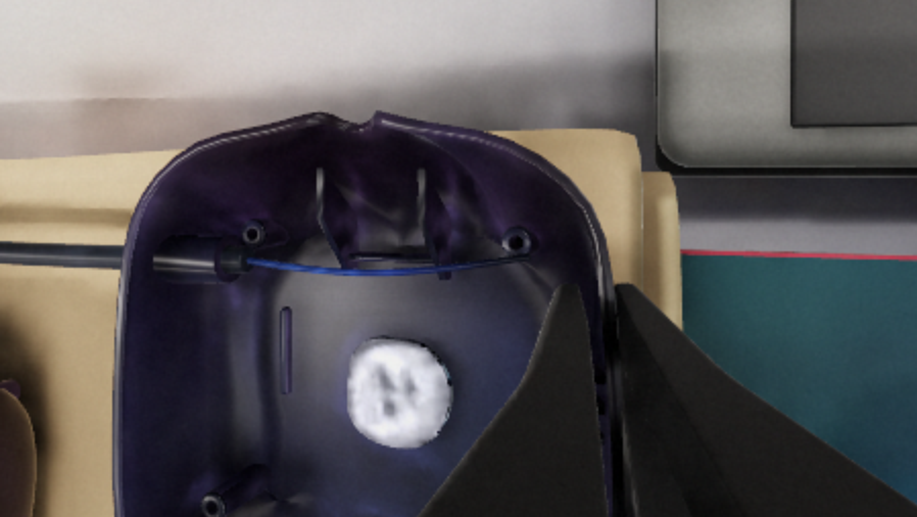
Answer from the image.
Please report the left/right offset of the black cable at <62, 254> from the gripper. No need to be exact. Left: 11 centimeters.
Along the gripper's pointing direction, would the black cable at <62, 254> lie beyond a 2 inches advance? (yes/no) No.
